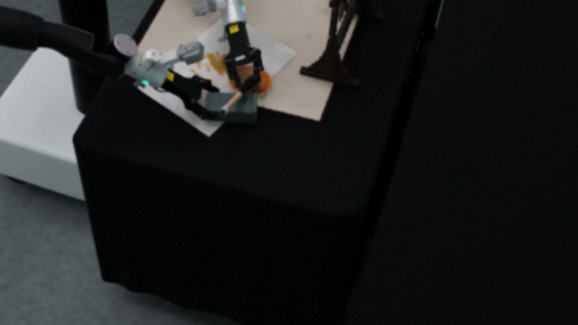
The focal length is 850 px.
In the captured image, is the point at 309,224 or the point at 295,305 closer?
the point at 309,224

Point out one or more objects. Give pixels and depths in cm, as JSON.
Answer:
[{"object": "dark brown wooden brush rack", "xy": [329, 65], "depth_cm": 203.7}]

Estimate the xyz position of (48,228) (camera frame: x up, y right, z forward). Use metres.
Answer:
(-0.209, -0.759, 2.652)

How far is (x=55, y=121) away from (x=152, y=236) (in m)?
0.643

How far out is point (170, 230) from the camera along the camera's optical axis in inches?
82.19

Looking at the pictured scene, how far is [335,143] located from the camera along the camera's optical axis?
196.6cm

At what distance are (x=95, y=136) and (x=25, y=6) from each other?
5.084ft

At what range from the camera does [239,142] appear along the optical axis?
1953 mm

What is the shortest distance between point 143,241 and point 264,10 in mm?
681

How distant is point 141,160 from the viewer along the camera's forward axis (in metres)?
1.908

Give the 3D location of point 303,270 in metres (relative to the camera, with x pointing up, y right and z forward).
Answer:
(-0.261, 0.034, 2.052)

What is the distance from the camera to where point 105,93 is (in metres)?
2.027

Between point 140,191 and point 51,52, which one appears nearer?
point 140,191

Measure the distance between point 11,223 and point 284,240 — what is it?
110.7 centimetres

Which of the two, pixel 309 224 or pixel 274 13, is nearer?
pixel 309 224

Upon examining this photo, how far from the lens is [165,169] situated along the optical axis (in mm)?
1899

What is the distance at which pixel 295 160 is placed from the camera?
1930 millimetres

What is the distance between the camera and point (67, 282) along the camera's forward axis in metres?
2.538
